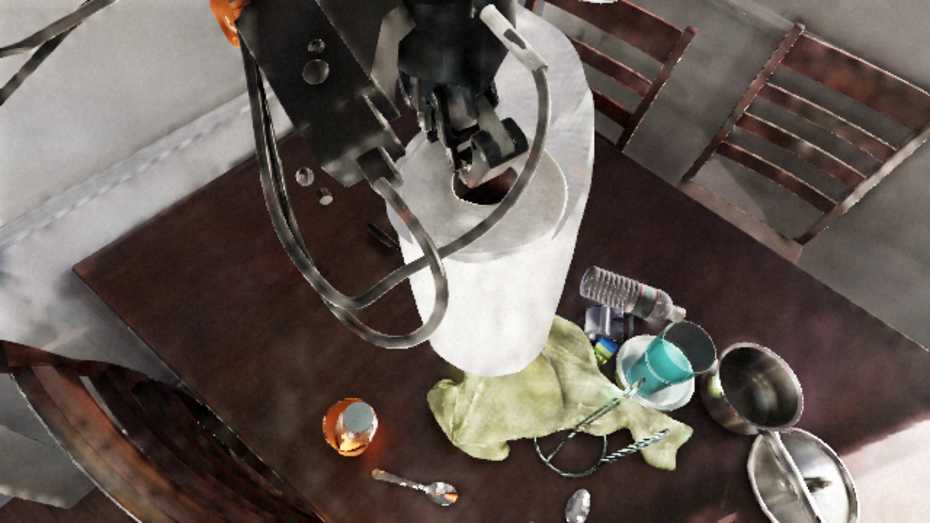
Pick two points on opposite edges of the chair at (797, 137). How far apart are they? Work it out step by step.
Actual size: about 41.4 cm
Edge pixels: (742, 97), (869, 190)
Apparent size = sqrt((869 - 742)^2 + (190 - 97)^2) = 157 px
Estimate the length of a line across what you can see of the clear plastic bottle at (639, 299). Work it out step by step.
Actual size: about 18.3 cm
Edge pixels: (582, 278), (675, 313)
Apparent size = sqrt((675 - 582)^2 + (313 - 278)^2) = 99 px
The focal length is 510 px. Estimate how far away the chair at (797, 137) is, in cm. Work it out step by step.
Distance from the camera = focal length * actual size / apparent size = 510 * 41.4 / 157 = 134.5 cm
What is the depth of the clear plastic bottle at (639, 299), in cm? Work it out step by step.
Distance from the camera = focal length * actual size / apparent size = 510 * 18.3 / 99 = 94.3 cm
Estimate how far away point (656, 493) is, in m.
0.834
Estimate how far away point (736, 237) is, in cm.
114.8
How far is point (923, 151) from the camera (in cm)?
133.9
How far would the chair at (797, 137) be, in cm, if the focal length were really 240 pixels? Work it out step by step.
Distance from the camera = focal length * actual size / apparent size = 240 * 41.4 / 157 = 63.3 cm
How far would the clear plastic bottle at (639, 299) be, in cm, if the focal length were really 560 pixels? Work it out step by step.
Distance from the camera = focal length * actual size / apparent size = 560 * 18.3 / 99 = 103.5 cm
